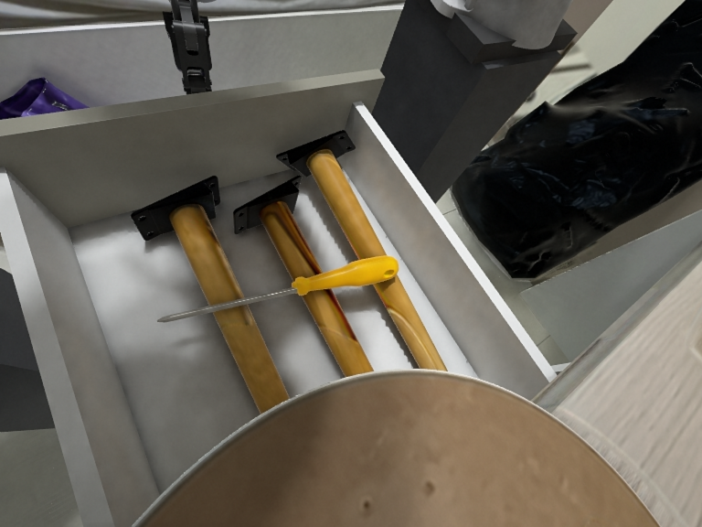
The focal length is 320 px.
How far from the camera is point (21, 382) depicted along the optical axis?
0.387m

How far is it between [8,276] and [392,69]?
1.866 ft

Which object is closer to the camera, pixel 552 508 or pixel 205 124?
pixel 552 508

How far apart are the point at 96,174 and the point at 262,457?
0.925ft

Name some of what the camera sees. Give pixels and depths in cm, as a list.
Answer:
- screwdriver (339, 277): 30.2 cm

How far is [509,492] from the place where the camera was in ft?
0.466

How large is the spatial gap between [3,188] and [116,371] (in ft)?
0.520

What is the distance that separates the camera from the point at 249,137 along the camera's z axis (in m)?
0.326

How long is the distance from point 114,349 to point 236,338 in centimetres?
10.6

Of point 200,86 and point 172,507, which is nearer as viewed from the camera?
point 172,507

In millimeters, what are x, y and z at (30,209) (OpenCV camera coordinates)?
(-243, -41, 241)

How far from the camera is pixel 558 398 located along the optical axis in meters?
0.191

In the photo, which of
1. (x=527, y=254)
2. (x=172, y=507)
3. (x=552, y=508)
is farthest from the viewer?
(x=527, y=254)

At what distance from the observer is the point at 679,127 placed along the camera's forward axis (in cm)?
72.8

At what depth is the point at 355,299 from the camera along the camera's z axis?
355 mm

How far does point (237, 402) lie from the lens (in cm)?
28.3

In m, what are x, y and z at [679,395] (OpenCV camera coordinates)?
(0.216, 0.087, 0.208)

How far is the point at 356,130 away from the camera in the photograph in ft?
1.220
